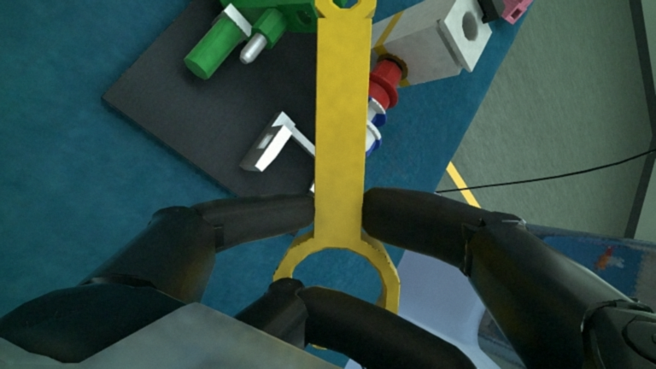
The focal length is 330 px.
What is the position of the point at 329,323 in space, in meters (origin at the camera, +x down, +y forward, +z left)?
(0.033, 0.079, 0.000)

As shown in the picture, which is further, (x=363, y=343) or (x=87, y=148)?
(x=87, y=148)

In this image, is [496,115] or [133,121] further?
[496,115]

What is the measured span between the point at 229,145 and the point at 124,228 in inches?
3.30

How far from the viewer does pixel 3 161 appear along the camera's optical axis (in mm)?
173

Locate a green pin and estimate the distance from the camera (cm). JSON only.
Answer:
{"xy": [213, 42], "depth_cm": 19.9}

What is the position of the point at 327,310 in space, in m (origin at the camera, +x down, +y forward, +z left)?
(0.030, 0.080, 0.000)

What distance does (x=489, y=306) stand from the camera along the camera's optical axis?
0.067m

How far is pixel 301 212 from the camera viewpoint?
10.4cm

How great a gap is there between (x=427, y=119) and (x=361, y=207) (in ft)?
0.977

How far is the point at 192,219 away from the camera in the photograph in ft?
0.237

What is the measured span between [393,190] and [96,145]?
0.184 metres

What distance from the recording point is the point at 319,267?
0.299 metres

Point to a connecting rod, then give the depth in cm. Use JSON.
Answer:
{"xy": [335, 173], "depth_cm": 10.6}

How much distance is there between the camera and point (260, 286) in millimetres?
265

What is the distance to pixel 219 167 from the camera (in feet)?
0.752

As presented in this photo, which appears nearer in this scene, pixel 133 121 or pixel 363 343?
pixel 363 343

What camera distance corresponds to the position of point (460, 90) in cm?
41.0

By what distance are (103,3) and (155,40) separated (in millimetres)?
33
